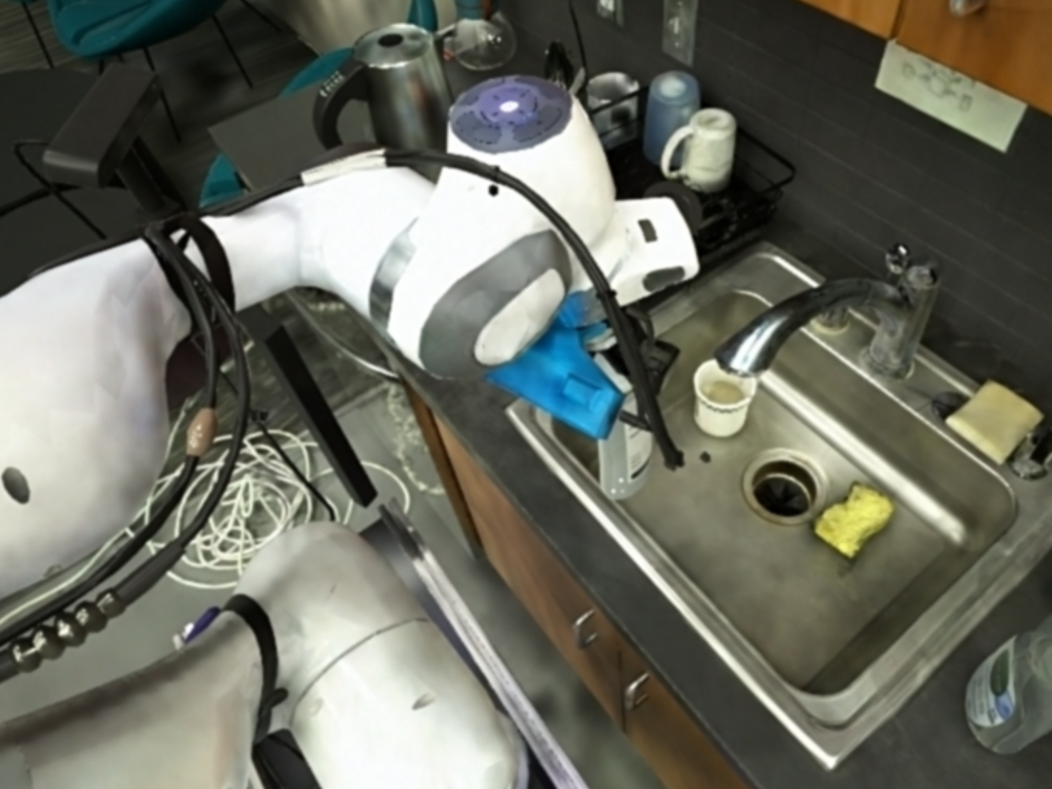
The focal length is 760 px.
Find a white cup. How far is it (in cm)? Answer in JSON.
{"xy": [704, 157], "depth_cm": 110.1}
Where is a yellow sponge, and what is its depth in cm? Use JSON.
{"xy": [854, 520], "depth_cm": 97.9}
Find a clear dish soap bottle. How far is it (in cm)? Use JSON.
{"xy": [1018, 704], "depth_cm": 62.9}
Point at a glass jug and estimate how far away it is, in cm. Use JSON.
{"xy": [478, 48], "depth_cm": 143.3}
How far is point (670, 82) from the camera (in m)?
1.11
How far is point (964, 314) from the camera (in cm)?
101.0
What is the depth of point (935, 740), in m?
0.72
